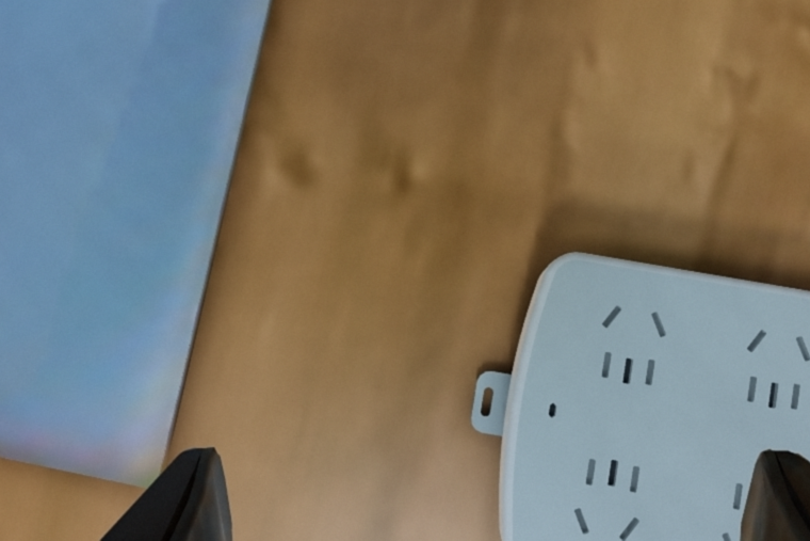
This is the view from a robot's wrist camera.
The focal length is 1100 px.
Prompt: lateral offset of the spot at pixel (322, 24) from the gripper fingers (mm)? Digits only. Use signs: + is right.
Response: -43

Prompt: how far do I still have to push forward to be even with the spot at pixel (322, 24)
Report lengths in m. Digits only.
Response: 0.261

